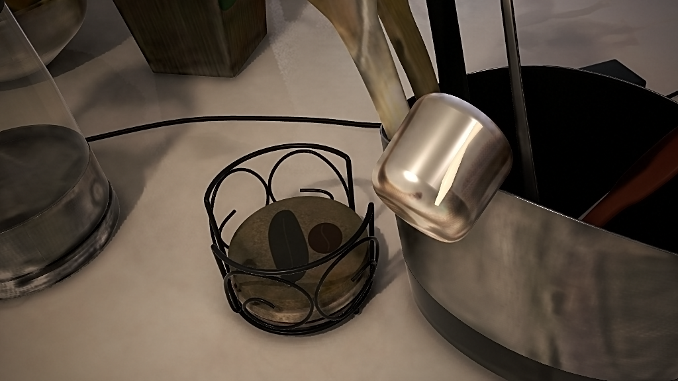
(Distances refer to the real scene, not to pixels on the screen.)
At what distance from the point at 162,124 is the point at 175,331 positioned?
0.880ft

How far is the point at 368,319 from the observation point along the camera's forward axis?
0.42m

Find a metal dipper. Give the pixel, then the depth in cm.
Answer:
(440, 185), 22.4 cm

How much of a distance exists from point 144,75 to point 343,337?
1.485 feet

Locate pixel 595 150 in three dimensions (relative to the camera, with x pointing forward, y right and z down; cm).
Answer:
(36.0, 15.4, -2.4)

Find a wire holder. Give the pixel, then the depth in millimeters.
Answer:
(228,288), 412 millimeters

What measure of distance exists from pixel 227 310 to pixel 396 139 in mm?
252

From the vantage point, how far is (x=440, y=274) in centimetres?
34.9

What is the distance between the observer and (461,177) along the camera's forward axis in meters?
0.23

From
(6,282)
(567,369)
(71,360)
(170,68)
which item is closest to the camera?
(567,369)

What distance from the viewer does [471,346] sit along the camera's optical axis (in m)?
0.37

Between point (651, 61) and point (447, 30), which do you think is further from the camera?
point (651, 61)

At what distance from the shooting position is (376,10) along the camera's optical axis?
277 millimetres

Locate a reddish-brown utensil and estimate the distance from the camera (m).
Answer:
(634,185), 0.309 m

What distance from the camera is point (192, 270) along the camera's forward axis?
47.3 centimetres

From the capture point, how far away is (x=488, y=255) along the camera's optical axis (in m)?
0.30

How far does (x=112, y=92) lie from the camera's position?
693 mm

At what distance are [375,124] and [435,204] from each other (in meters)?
0.37

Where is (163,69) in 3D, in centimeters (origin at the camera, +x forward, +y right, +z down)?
(70.6, -20.6, -14.3)

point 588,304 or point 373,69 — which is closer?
point 588,304
